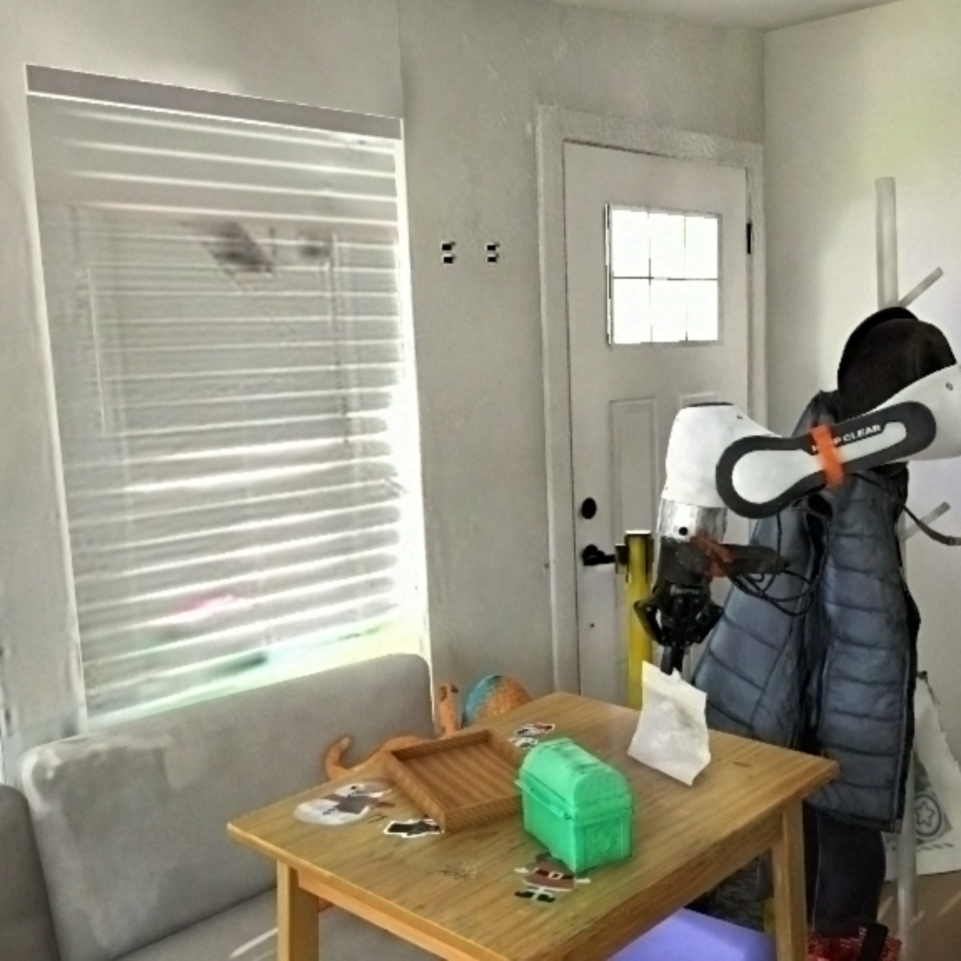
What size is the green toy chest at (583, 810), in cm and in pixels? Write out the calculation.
Physical span ≈ 16.5 cm
Edges: (525, 757), (632, 855)
Span in pixels = √((632 − 525)² + (855 − 757)²) = 145 px
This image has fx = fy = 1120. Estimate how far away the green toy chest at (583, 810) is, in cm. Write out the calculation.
Distance = focal length × physical span / span in pixels = 1120 × 16.5 / 145 = 127.4 cm
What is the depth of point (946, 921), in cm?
284.1
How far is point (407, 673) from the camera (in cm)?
253.9
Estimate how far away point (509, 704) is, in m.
2.48
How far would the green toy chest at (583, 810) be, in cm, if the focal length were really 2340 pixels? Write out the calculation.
Distance = focal length × physical span / span in pixels = 2340 × 16.5 / 145 = 266.3 cm
